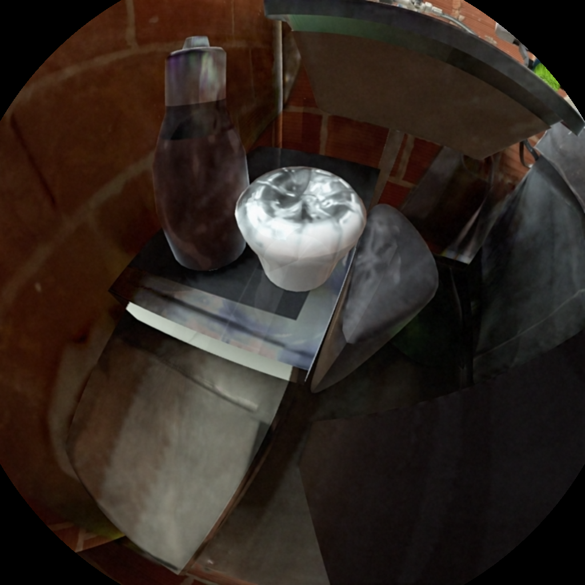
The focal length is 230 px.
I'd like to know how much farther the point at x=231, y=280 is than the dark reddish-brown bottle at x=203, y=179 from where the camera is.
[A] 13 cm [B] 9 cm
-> [B] 9 cm
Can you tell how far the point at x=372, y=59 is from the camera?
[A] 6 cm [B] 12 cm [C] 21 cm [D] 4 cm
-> [C] 21 cm
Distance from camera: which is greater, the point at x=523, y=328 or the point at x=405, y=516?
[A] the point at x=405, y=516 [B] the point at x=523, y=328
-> [B] the point at x=523, y=328
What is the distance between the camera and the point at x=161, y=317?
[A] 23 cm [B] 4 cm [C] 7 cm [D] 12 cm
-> [A] 23 cm
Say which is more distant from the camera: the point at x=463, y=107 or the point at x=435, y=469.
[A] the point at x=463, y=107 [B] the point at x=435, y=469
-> [A] the point at x=463, y=107
